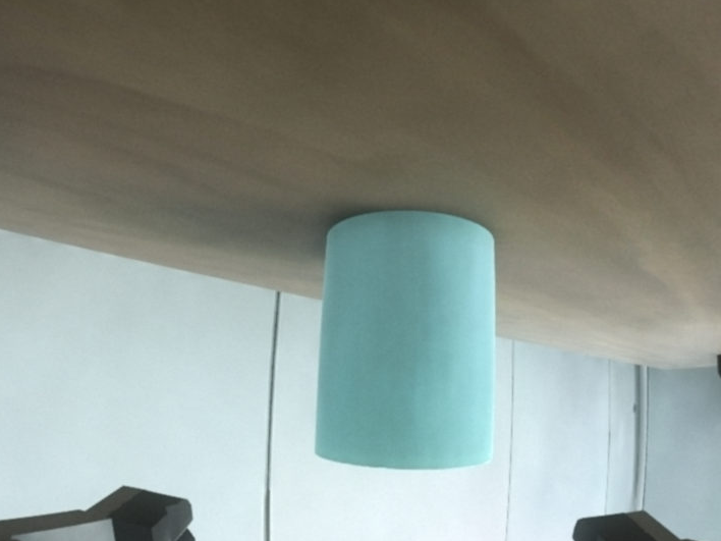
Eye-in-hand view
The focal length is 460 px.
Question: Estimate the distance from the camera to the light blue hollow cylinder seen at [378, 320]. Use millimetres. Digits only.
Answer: 139

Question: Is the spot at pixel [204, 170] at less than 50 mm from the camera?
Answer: No.

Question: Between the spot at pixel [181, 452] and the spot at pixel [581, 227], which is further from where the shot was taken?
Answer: spot at pixel [181, 452]

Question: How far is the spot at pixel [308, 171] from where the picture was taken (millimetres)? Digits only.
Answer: 124

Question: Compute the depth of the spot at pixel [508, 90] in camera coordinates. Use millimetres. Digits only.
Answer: 83

